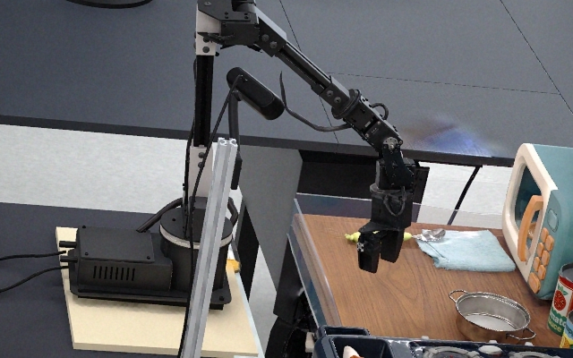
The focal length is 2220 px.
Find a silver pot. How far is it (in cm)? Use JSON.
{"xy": [500, 314], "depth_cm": 297.0}
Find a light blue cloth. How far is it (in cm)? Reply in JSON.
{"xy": [474, 249], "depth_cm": 313.0}
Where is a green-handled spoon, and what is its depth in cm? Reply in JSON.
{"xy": [438, 234], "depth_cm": 313.8}
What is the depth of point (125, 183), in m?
4.682
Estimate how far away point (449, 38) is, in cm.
372.8
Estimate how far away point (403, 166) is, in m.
2.817
